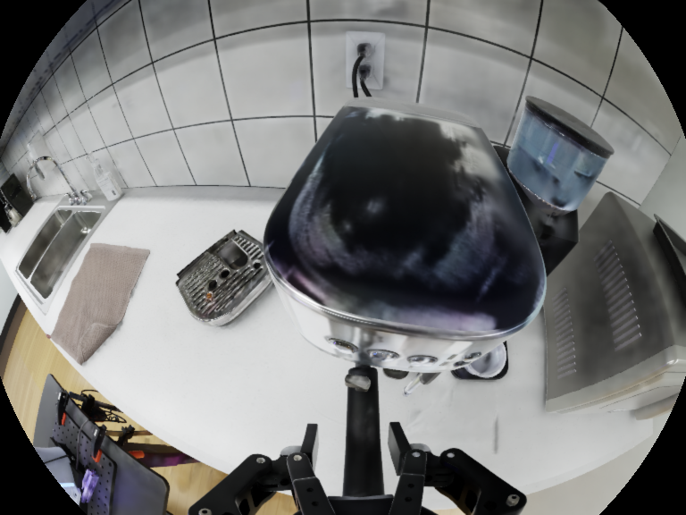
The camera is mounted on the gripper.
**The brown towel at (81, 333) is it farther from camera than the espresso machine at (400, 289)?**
Yep.

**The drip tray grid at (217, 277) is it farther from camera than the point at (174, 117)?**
Nope.

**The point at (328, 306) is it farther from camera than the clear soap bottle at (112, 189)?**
Nope.

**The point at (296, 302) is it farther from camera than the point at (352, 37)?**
Nope.

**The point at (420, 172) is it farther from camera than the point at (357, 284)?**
Yep.

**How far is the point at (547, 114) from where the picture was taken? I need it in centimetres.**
About 15.2 cm.

